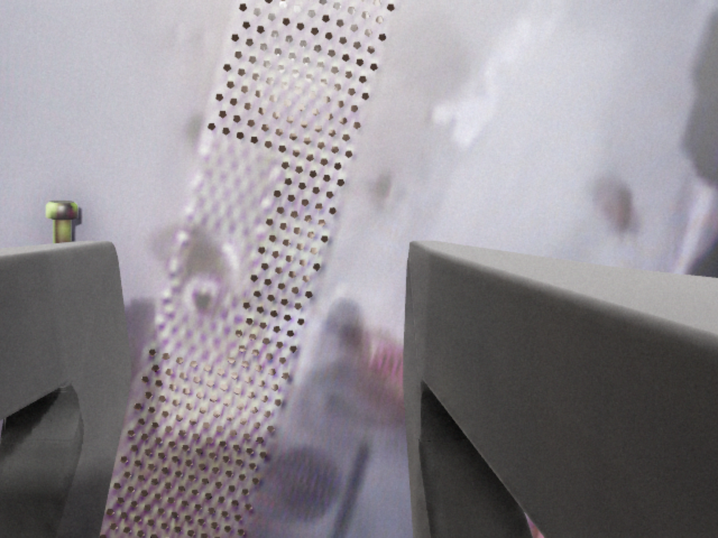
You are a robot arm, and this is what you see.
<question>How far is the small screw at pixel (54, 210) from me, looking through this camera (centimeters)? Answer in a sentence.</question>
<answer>The small screw at pixel (54, 210) appears at a camera distance of 10.9 centimeters.</answer>
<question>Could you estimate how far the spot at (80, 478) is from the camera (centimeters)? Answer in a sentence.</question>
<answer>From the lens, the spot at (80, 478) is about 6.1 centimeters away.</answer>
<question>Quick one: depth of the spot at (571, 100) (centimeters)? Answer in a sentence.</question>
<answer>The image puts the spot at (571, 100) at a depth of 11.8 centimeters.</answer>
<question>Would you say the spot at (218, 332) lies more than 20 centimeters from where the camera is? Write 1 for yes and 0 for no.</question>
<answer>0</answer>
